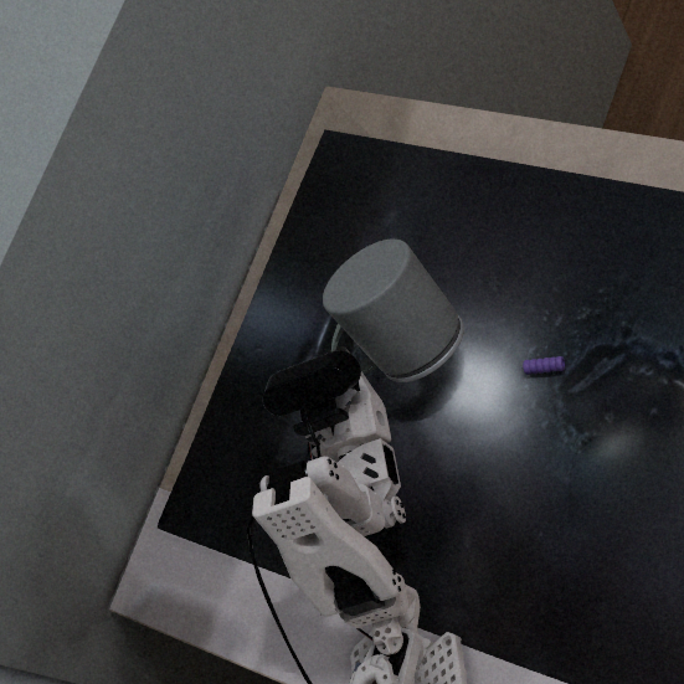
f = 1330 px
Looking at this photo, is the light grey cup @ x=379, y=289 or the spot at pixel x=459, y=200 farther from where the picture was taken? the spot at pixel x=459, y=200
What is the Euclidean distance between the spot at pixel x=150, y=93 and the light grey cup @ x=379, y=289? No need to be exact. 0.3 m
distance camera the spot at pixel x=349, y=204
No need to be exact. 1.4 m
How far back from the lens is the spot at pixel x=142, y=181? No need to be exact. 1.2 m
